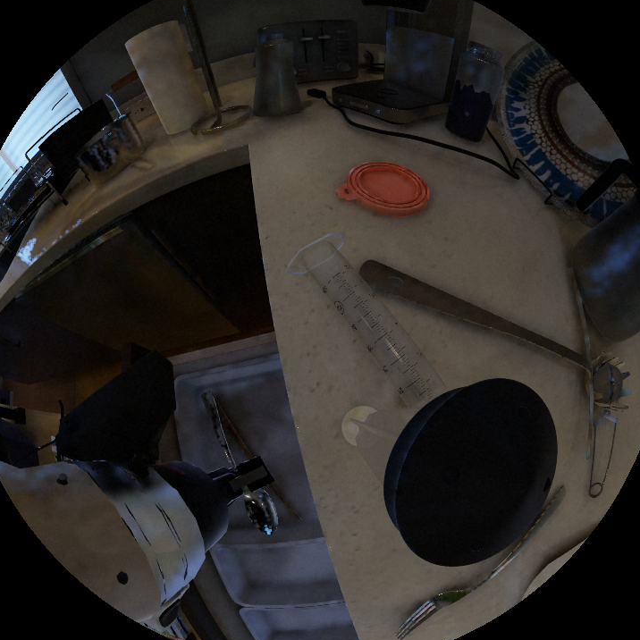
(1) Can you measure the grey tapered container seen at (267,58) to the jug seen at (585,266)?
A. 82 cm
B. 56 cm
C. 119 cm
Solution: B
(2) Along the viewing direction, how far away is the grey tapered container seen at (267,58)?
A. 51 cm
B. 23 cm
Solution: B
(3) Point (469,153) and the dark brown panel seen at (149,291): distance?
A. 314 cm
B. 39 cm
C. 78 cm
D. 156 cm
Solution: C
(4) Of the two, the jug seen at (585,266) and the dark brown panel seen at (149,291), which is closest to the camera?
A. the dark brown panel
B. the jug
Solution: B
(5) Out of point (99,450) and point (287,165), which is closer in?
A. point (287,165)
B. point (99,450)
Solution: B
